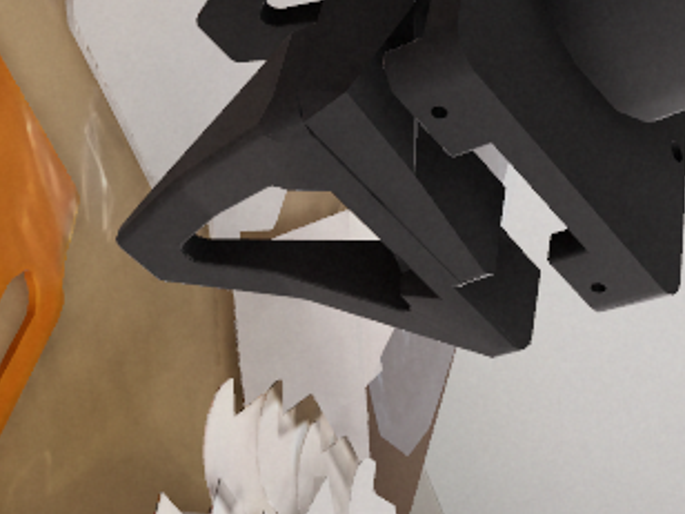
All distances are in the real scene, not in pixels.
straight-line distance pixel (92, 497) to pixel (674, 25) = 15 inches
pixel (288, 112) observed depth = 8 inches
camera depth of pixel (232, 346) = 25 inches
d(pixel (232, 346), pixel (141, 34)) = 6 inches
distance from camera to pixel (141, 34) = 22 inches
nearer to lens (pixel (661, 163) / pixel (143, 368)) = pixel (661, 163)
